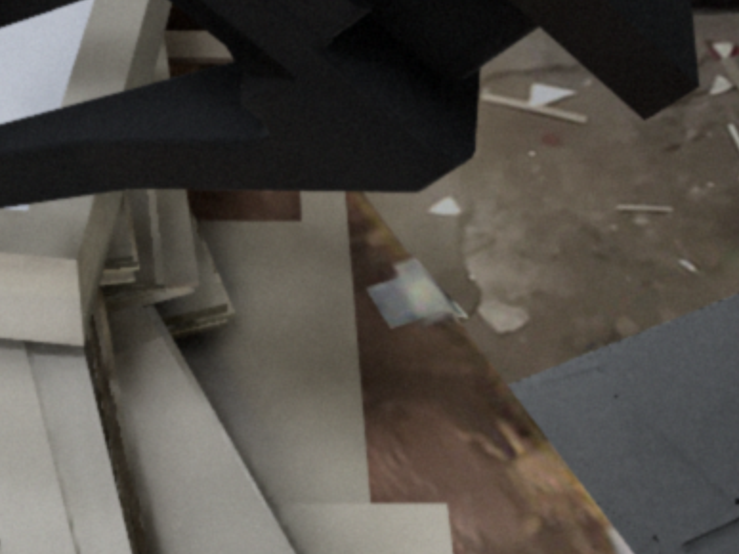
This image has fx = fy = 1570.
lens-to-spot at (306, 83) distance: 15.3 cm
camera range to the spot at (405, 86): 16.0 cm
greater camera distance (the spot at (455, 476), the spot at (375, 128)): the spot at (455, 476)
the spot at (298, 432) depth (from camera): 28.5 cm
